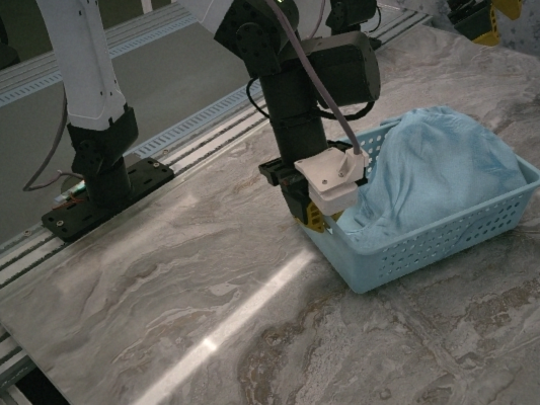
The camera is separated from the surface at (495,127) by 937 mm.
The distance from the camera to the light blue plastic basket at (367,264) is 618 mm.
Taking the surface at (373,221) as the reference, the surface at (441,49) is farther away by 439 mm.
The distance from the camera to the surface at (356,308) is 650 mm.
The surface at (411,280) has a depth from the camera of 679 mm.
